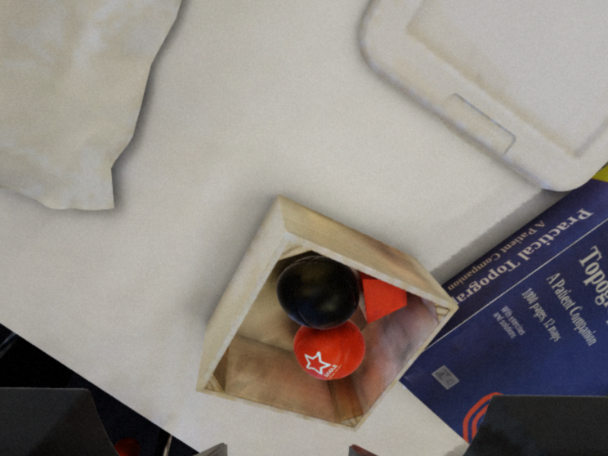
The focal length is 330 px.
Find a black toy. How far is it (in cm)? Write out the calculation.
Pixel: (310, 279)
Endpoints: (279, 276), (356, 308)
Apparent size = sqrt((356 - 279)^2 + (308 - 276)^2) = 83 px
Physical size: about 5.8 cm
Depth = focal length * physical size / apparent size = 330 * 5.8 / 83 = 23.1 cm
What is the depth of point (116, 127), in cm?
20.1
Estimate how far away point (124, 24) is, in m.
0.184
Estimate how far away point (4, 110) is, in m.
0.173
